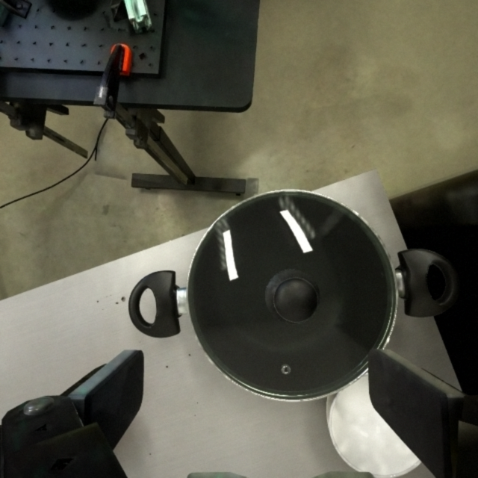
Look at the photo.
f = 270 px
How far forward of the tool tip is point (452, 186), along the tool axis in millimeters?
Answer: 269 mm
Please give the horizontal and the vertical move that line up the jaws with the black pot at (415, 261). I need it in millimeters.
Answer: right 201 mm; up 36 mm
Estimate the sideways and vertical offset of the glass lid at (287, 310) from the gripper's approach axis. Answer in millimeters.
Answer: right 41 mm; down 11 mm
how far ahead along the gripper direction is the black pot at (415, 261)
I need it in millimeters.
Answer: 199 mm
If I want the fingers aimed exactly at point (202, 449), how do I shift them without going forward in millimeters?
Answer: left 64 mm; down 259 mm
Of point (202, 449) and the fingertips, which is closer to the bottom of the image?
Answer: point (202, 449)
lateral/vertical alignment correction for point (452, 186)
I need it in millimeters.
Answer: right 305 mm; up 144 mm
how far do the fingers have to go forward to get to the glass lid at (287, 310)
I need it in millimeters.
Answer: 153 mm
